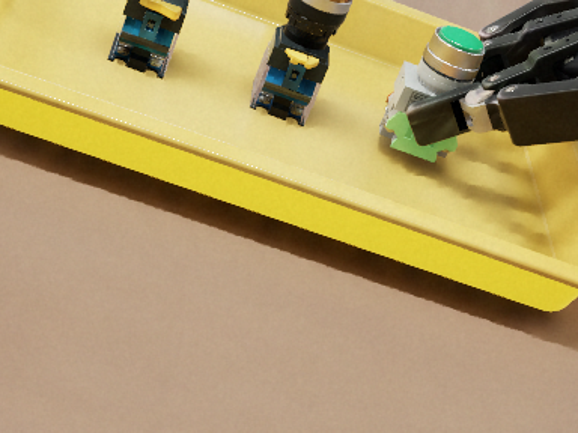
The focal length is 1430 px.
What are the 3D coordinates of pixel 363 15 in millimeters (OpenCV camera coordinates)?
(42, -115, 815)

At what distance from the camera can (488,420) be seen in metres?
0.553

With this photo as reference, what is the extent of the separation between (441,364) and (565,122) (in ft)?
0.475

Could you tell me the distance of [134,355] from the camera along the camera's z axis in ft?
1.655

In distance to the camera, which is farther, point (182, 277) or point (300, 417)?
point (182, 277)

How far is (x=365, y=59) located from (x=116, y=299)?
13.02 inches

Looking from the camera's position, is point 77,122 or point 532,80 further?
point 532,80

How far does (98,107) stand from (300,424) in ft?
0.530

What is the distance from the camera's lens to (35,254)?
0.535 meters

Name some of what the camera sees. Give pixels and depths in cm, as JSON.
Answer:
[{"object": "push button", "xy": [143, 20], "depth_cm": 68.1}]

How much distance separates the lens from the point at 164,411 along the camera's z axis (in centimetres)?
48.4

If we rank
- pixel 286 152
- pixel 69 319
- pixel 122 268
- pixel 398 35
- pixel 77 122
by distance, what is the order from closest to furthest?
1. pixel 69 319
2. pixel 122 268
3. pixel 77 122
4. pixel 286 152
5. pixel 398 35

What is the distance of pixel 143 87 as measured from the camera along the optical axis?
2.235ft

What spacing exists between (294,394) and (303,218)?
0.389ft

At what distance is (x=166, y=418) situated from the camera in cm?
48.0

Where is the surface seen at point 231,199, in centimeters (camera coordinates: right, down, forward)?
(-2.5, -0.7, 61.7)

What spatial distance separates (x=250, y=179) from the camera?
60.7cm

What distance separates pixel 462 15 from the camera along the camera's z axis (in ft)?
3.149
